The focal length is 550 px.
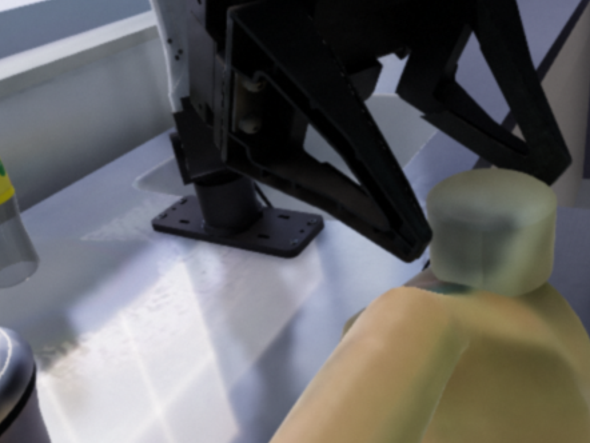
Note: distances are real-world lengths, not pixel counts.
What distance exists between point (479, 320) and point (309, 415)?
6.2cm

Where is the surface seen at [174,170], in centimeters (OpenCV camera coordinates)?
(-18.4, -8.0, 83.9)

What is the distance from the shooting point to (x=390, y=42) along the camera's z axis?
0.695ft

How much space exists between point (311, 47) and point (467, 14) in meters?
0.066

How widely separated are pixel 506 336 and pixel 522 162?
0.067 meters

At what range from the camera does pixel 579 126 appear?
180.6 cm

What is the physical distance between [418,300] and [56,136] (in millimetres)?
759

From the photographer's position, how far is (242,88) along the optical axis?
166 mm

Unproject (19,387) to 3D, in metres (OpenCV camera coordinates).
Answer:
(-0.083, 0.050, 0.169)

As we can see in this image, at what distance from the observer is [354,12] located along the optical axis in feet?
0.583

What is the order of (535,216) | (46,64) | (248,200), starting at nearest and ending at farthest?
(535,216), (248,200), (46,64)

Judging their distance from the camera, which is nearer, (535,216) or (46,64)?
(535,216)

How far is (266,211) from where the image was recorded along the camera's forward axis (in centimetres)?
61.3

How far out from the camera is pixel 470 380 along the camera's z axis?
135mm

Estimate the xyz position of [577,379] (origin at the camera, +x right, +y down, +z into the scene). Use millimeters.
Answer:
(72, 40, 142)

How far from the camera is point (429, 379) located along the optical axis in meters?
0.110

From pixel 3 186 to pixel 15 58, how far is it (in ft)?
1.173

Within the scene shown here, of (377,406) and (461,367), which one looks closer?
(377,406)

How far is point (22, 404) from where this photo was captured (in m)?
0.170

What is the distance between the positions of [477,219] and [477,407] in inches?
1.92

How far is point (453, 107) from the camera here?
20.5cm

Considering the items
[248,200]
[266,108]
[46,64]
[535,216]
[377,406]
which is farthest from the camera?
[46,64]
